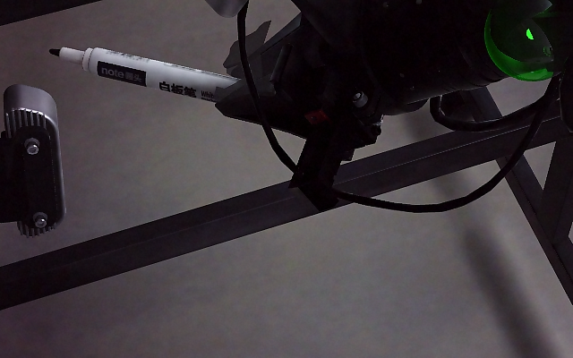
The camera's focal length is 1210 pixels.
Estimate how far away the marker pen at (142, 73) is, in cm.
64.8
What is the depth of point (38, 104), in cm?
56.9
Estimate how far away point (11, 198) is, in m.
0.584
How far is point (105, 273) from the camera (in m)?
1.133
